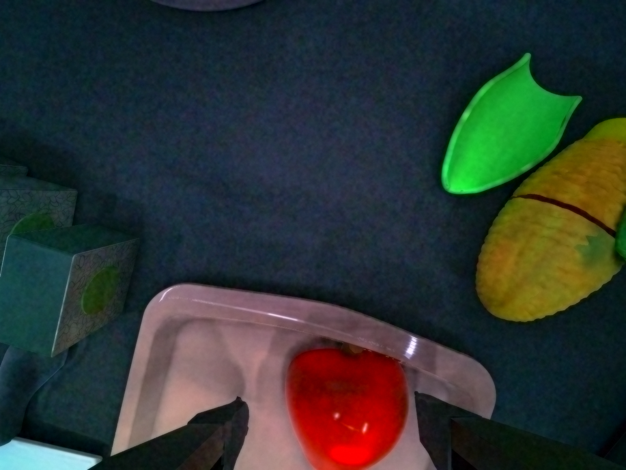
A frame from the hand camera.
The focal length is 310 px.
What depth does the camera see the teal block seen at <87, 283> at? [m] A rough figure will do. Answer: about 0.11 metres
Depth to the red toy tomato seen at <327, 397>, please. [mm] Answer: about 113 millimetres
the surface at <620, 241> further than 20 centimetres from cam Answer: no
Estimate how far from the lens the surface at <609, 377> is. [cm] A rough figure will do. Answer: about 14 centimetres
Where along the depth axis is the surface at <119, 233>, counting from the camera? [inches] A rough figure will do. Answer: about 5 inches
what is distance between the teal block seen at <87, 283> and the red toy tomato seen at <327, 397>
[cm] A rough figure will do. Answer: about 9 centimetres
